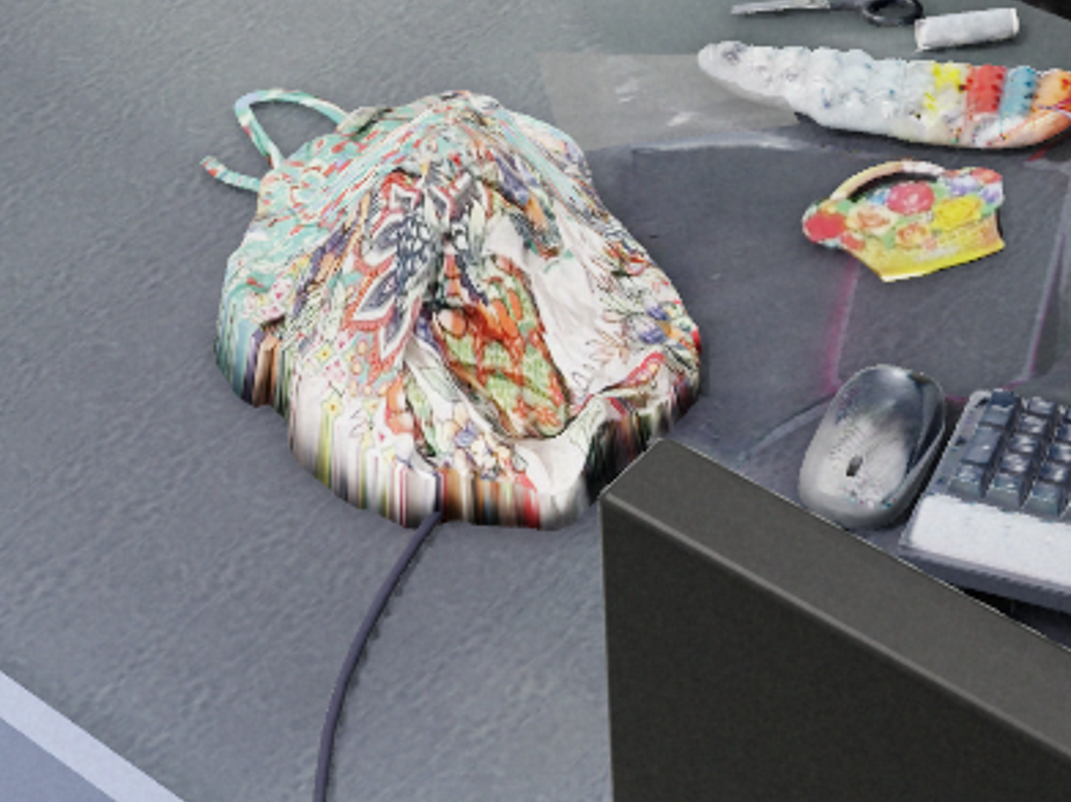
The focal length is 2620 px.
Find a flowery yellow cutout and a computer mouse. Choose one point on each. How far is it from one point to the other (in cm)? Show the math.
Flowery yellow cutout: at (965, 209), depth ~ 147.2 cm
Computer mouse: at (836, 477), depth ~ 133.3 cm
Difference in the image plane ~ 19.3 cm
Depth difference = 147.2 - 133.3 = 13.9 cm
Total distance = sqrt(difference in the image plane**2 + depth difference**2) = sqrt(19.3**2 + 13.9**2) = 23.8 cm
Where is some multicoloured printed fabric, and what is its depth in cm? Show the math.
Pixel: (420, 354)
Edges: (219, 310), (687, 310)
Apparent size = 687 - 219 = 468 px
True size ~ 25.7 cm
Distance from the camera = focal length * true size / apparent size = 2620 * 25.7 / 468 = 143.9 cm
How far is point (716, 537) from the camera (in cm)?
79.9
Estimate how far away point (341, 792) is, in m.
1.276
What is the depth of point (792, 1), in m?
1.605
